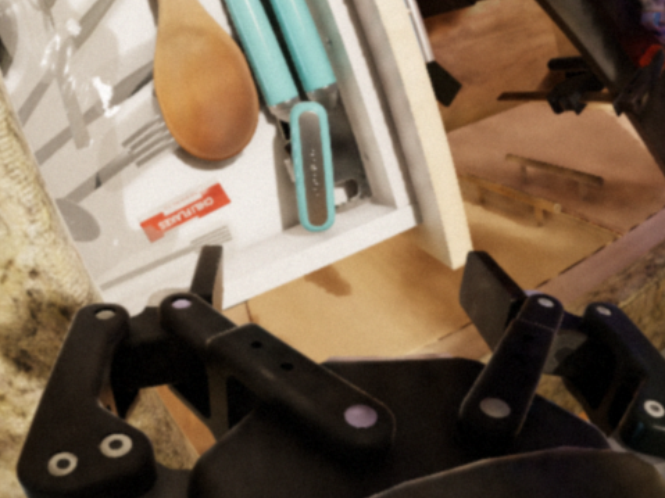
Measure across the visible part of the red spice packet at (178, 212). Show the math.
Real size ≈ 5.9 cm
Endpoints: (152, 226), (223, 189)
Size in the image = √((223 - 152)² + (226 - 189)²) = 80 px
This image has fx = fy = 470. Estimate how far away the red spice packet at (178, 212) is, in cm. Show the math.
Distance = focal length · real size / size in the image = 470 · 5.9 / 80 = 34.7 cm
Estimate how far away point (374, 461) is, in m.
0.072
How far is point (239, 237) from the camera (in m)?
0.353
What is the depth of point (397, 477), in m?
0.068
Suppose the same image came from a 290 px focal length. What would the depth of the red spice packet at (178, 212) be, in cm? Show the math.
Distance = focal length · real size / size in the image = 290 · 5.9 / 80 = 21.4 cm
